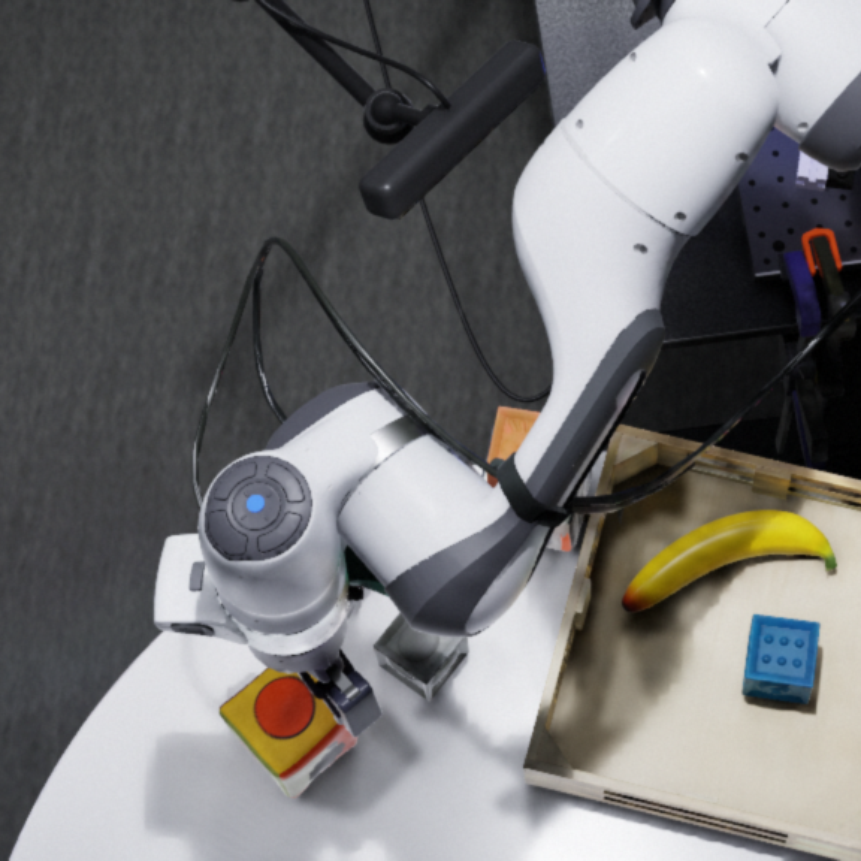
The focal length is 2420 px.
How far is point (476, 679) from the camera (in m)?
1.98
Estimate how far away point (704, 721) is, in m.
1.96
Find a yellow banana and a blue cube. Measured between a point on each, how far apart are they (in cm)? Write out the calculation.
Yellow banana: at (676, 567), depth ≈ 197.5 cm
Blue cube: at (788, 659), depth ≈ 192.9 cm
Gap across the image ≈ 11.3 cm
Depth gap = 197.5 − 192.9 = 4.6 cm
Distance = √(gap across the image² + depth gap²) = √(11.3² + 4.6²) = 12.2 cm
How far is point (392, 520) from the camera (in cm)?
154.3
